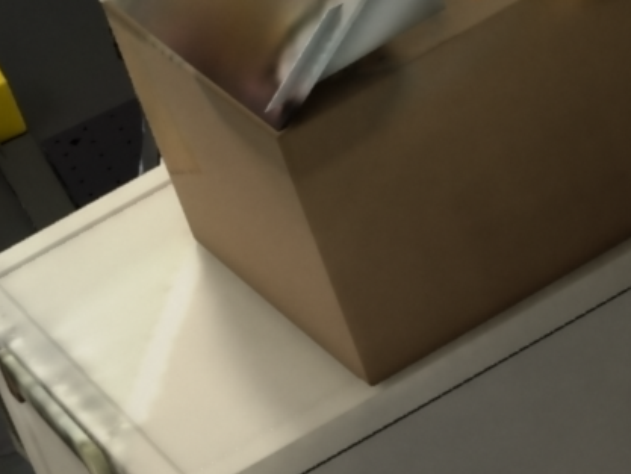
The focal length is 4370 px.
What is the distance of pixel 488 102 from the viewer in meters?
2.179

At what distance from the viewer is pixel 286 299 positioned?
89.31 inches

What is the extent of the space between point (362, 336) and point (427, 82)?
0.135m

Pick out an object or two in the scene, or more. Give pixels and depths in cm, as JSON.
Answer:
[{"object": "cardboard box", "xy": [404, 153], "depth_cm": 216.8}]

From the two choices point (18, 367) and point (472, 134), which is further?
point (18, 367)

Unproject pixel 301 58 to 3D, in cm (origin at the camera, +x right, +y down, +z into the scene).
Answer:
(-0.7, -8.7, 213.7)

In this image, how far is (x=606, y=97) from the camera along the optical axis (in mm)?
2210

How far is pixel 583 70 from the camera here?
2.197 m

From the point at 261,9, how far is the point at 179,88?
0.079 meters

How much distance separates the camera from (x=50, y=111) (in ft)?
12.284

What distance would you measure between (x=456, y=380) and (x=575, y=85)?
16.2 centimetres

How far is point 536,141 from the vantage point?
220.0 cm

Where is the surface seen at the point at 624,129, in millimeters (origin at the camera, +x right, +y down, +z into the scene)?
(156, -54, 2222)

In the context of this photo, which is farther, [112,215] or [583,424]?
[112,215]

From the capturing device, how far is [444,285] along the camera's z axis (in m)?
2.207

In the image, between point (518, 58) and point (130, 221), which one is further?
point (130, 221)

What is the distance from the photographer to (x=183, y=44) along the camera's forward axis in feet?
7.316

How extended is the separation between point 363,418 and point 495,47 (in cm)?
19.9
